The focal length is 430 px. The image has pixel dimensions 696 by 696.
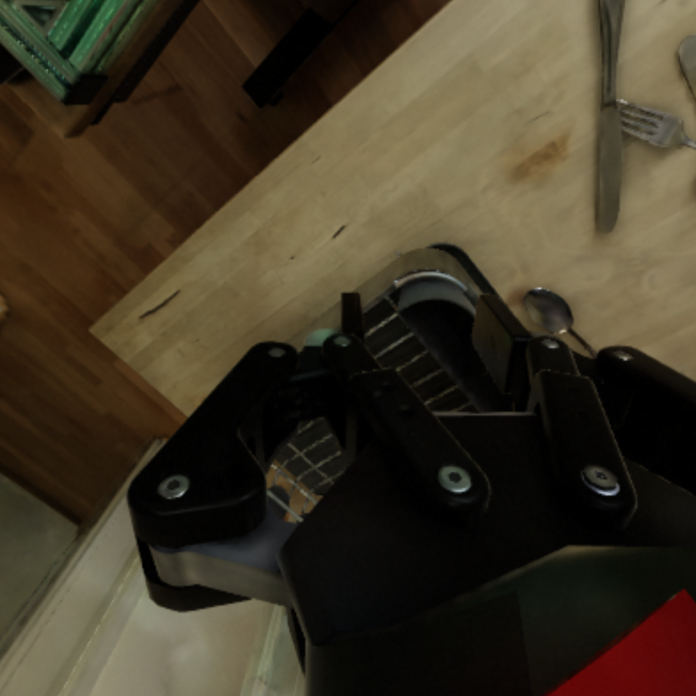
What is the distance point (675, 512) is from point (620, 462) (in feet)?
0.04

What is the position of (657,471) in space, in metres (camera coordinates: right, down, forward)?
(0.080, 0.031, 0.113)

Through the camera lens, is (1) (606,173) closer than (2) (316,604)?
No

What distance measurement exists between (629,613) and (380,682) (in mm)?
24

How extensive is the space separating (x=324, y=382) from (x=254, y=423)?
2.6cm

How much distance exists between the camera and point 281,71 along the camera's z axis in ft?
3.58

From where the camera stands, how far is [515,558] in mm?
69

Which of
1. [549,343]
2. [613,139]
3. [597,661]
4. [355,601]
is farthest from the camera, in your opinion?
[613,139]

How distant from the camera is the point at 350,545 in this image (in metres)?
0.07

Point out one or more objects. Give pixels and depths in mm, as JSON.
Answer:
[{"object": "silver knife", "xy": [613, 9], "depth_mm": 353}, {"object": "fork", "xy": [672, 134], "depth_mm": 394}]

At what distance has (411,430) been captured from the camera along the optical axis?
0.09m

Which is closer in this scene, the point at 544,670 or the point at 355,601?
the point at 544,670

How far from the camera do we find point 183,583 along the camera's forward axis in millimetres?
80

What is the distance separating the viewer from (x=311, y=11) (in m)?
1.01

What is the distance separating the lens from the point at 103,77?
43.4cm

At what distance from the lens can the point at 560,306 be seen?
502 millimetres

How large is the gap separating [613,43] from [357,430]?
456mm

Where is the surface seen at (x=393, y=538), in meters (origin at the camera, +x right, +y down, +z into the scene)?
(0.007, 0.030, 0.071)
